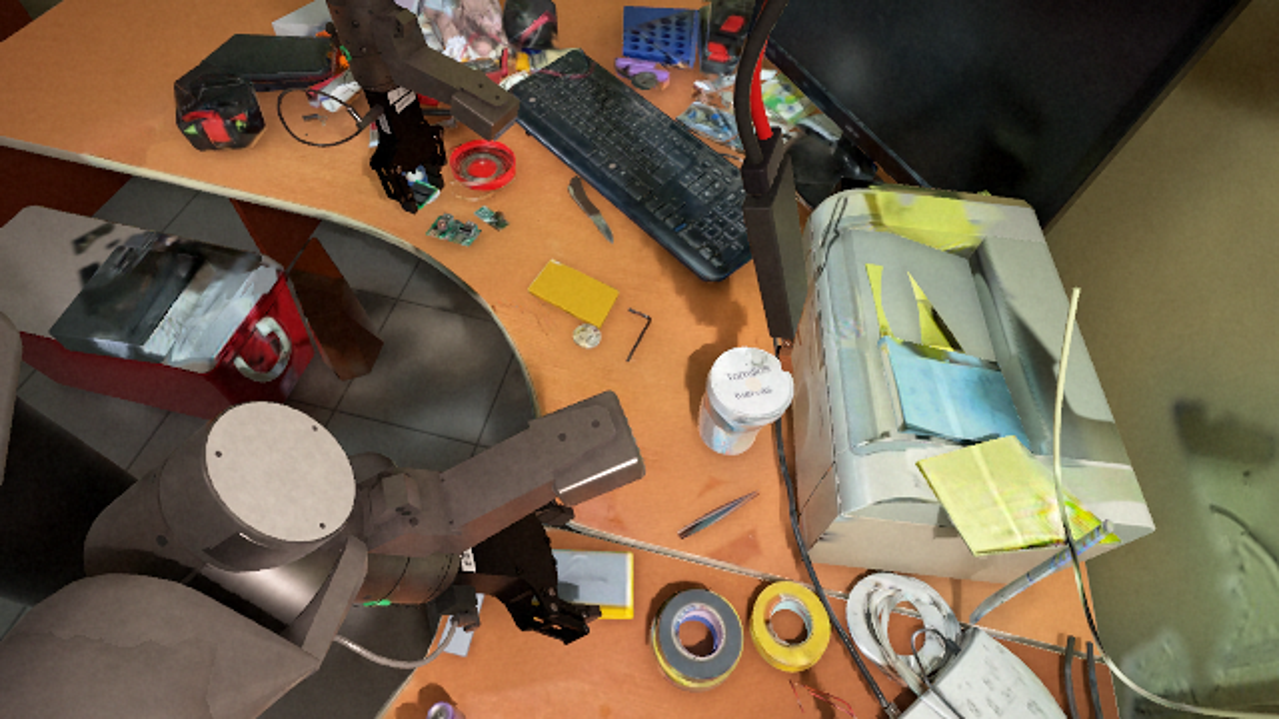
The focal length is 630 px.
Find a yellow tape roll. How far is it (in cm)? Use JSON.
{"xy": [820, 632], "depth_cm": 53.0}
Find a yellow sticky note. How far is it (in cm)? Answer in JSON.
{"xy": [996, 506], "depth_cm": 45.3}
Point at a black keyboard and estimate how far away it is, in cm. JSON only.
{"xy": [686, 200], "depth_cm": 82.2}
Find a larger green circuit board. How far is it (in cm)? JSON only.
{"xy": [462, 234], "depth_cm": 77.7}
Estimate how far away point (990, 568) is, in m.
0.565
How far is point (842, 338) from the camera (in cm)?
56.0
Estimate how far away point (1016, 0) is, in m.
0.597
